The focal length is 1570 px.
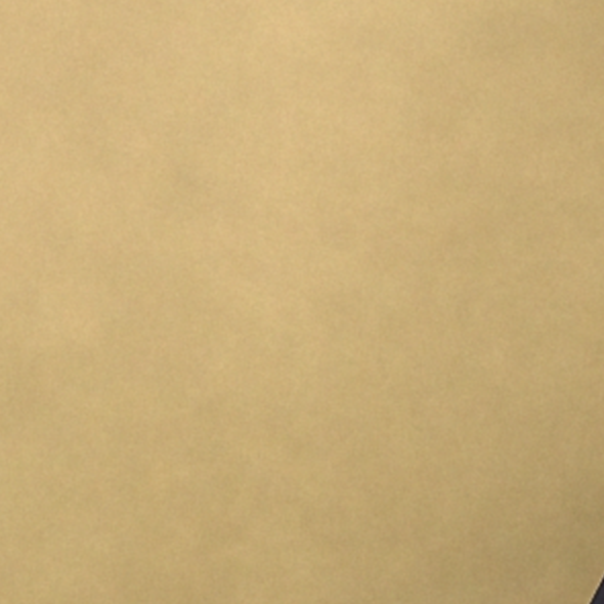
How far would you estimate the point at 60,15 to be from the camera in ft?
0.686

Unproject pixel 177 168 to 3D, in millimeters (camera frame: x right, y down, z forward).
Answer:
(-17, -18, 213)

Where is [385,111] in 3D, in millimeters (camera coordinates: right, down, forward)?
(11, -25, 211)

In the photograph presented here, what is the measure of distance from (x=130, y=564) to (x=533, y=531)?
59 mm

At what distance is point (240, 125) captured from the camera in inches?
8.35

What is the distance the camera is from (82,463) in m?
0.225

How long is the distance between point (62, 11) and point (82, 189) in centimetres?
2.4

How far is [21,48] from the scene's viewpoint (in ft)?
0.690

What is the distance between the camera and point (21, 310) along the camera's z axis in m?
0.219

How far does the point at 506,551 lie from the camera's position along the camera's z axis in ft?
0.743

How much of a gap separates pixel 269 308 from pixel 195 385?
16mm

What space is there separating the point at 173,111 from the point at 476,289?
4.8cm

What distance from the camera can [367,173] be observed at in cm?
21.3

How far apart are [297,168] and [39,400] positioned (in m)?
0.050

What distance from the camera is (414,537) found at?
226mm

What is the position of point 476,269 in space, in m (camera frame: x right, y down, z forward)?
(0.024, -0.004, 0.216)

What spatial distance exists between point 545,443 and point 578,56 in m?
0.053

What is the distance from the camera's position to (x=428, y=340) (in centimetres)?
21.8
